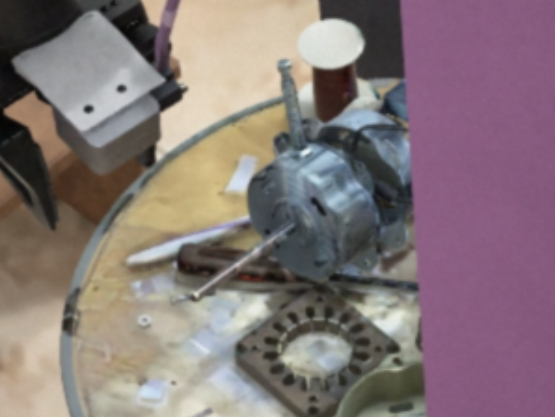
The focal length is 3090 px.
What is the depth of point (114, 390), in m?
1.865
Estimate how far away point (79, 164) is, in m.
2.505
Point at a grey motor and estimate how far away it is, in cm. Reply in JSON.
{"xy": [338, 164], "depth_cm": 183.9}
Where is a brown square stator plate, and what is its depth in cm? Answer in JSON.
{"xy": [291, 390], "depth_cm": 183.3}
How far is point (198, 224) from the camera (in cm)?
193.9
